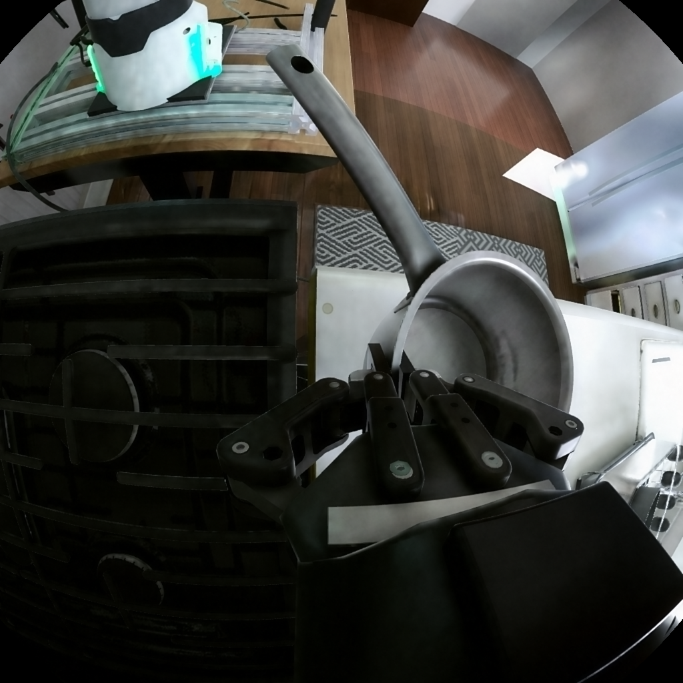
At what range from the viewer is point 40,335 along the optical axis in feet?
0.694

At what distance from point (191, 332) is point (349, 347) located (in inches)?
5.58

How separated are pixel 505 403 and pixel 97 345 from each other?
326mm

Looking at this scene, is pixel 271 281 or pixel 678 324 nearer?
pixel 271 281

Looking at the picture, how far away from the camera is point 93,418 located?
0.177m

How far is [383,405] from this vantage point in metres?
0.096

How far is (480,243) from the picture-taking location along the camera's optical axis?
4.723 feet

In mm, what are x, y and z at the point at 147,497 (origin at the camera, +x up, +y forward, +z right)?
(-158, 235, -197)

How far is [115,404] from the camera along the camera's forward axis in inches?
8.30

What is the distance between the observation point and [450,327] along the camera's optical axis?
0.782ft

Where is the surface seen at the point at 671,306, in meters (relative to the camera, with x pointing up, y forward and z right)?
(0.195, 0.952, 1.841)

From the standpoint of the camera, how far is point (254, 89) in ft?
1.008

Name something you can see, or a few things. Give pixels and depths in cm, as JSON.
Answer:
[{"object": "stove grate", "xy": [207, 223], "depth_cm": 21.1}, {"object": "silver saucepan", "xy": [470, 307], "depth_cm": 23.7}, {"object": "dish rack", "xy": [623, 469], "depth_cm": 29.6}]

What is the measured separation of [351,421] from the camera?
119mm

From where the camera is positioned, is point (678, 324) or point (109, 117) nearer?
point (109, 117)

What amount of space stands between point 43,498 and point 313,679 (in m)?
0.400

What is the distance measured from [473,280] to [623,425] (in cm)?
56.6
